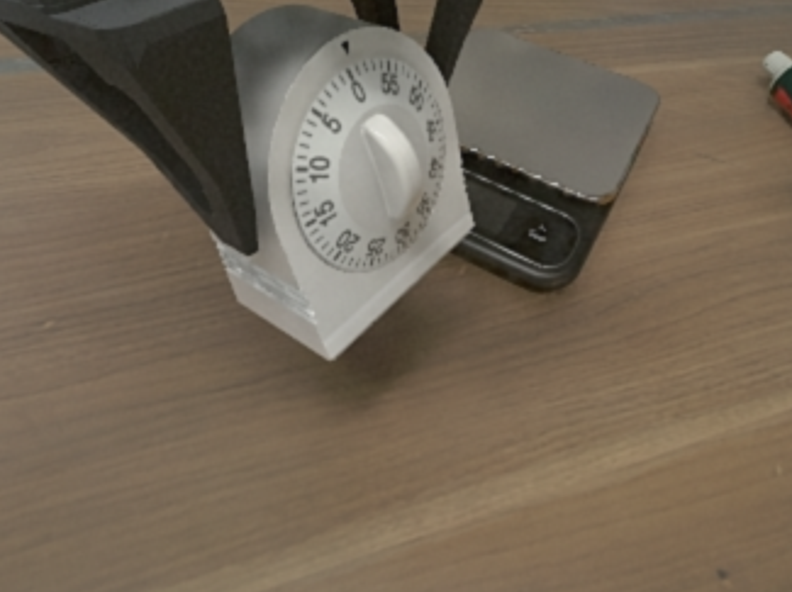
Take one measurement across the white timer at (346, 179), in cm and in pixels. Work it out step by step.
Actual span ≈ 9.6 cm
Opposite edges: (326, 357), (364, 22)
Apparent span = √((364 − 326)² + (357 − 22)²) = 337 px
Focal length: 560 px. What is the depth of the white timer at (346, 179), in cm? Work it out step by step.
Depth = focal length × actual span ÷ apparent span = 560 × 9.6 ÷ 337 = 16.0 cm
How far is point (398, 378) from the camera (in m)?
0.249
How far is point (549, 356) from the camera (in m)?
0.265
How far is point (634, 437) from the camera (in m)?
0.242
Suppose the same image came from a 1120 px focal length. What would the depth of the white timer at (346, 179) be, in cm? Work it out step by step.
Depth = focal length × actual span ÷ apparent span = 1120 × 9.6 ÷ 337 = 31.9 cm
